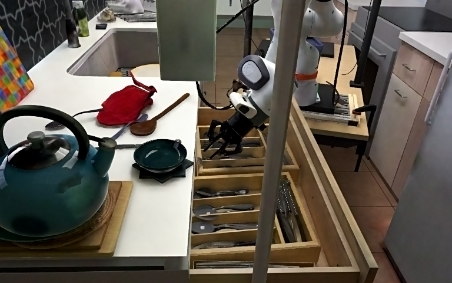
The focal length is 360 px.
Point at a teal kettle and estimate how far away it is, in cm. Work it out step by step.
Pixel: (66, 193)
Opposite edges: (58, 110), (58, 234)
Size in the image = 234 − 110 = 124 px
Physical size ≈ 20.4 cm
Distance from the camera = focal length × physical size ÷ size in the image = 360 × 20.4 ÷ 124 = 59.2 cm
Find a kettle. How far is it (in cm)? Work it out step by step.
Pixel: (57, 148)
Opposite edges: (10, 150), (70, 150)
Size in the image = 70 − 10 = 60 px
Physical size ≈ 9.9 cm
Distance from the camera = focal length × physical size ÷ size in the image = 360 × 9.9 ÷ 60 = 59.4 cm
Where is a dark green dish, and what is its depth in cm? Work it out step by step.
Pixel: (166, 161)
Opposite edges: (133, 155), (186, 155)
Size in the image = 186 − 133 = 53 px
Physical size ≈ 12.3 cm
Distance from the camera = focal length × physical size ÷ size in the image = 360 × 12.3 ÷ 53 = 83.5 cm
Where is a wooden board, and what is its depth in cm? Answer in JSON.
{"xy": [127, 191], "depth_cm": 76.4}
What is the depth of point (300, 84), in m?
1.489
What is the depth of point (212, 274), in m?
0.716
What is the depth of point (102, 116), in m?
1.040
